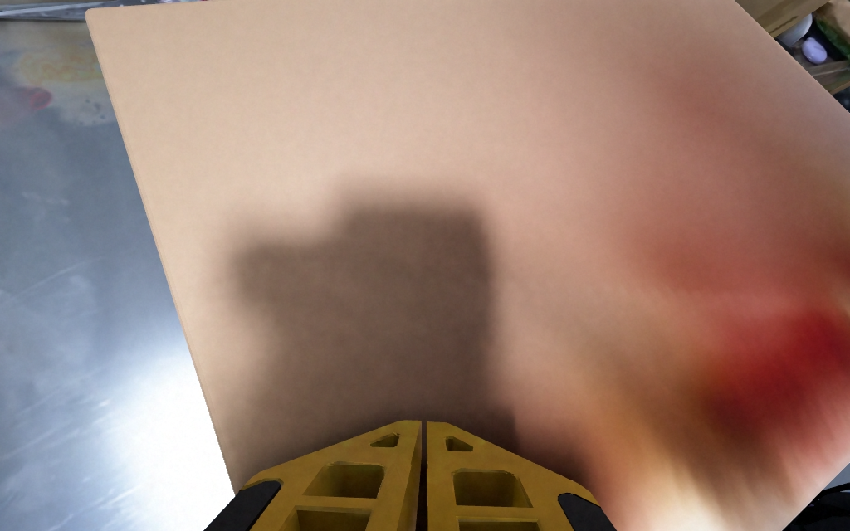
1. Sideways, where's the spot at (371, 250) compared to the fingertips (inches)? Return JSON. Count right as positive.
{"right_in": -0.6}
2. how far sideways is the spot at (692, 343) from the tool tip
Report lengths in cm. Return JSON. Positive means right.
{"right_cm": 8.3}
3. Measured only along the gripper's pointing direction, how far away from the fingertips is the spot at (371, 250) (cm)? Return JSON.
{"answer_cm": 3.8}
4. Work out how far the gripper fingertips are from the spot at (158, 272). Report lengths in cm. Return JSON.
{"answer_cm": 28.8}
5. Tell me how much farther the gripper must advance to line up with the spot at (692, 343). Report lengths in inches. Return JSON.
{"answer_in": 1.6}
